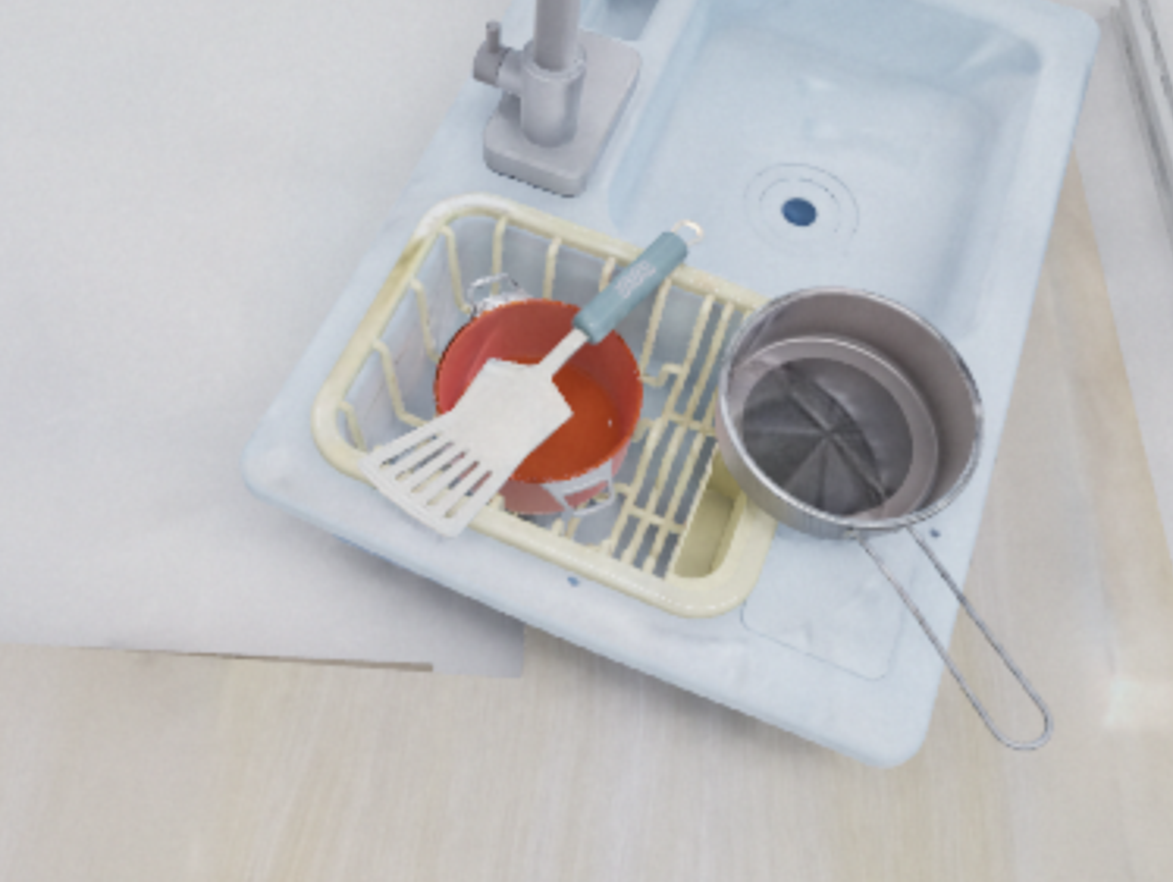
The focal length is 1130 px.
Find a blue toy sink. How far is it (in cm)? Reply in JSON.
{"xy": [769, 64], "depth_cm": 62.2}
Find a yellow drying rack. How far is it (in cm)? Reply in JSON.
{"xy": [732, 553], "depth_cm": 41.8}
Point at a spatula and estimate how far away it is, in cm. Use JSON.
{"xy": [503, 434], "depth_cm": 43.8}
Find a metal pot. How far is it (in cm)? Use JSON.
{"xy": [826, 431], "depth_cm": 44.2}
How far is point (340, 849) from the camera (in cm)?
45.2
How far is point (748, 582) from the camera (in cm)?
41.3
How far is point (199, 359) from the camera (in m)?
0.569
